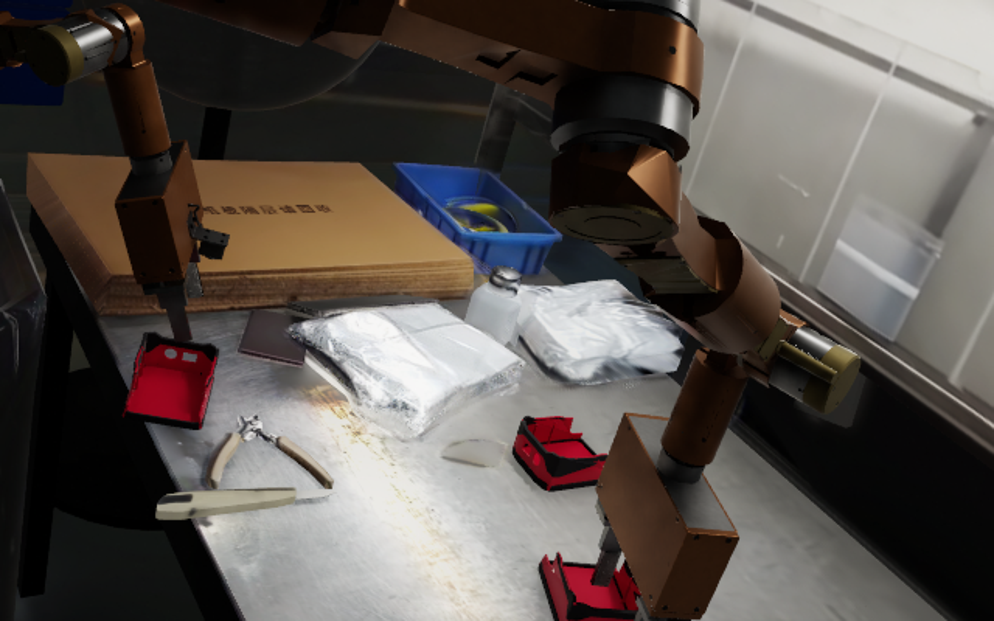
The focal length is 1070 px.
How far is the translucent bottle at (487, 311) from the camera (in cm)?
137.6
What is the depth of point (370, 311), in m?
1.29
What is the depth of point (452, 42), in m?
0.45
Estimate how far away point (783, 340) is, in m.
0.74
